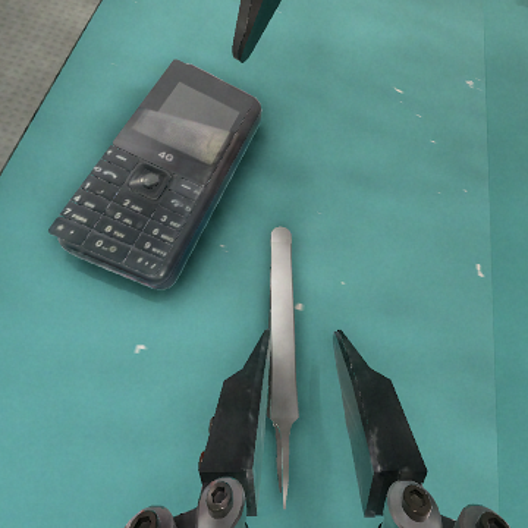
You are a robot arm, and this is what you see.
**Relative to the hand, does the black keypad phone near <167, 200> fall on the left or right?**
Left.

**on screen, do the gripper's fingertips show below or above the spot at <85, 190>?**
Below.

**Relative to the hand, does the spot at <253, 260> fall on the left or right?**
Left.

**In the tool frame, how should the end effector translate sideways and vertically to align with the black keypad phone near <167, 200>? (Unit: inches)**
Left 2.6 inches, up 2.0 inches.

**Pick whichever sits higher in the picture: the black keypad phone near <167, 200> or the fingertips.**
The black keypad phone near <167, 200>.

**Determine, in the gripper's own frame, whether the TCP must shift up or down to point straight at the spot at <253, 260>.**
Up.

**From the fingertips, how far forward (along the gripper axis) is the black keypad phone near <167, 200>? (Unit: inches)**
Approx. 1.6 inches.

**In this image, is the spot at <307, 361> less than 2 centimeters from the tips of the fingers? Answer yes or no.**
No.

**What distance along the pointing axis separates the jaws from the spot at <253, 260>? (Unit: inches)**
Approx. 1.7 inches.

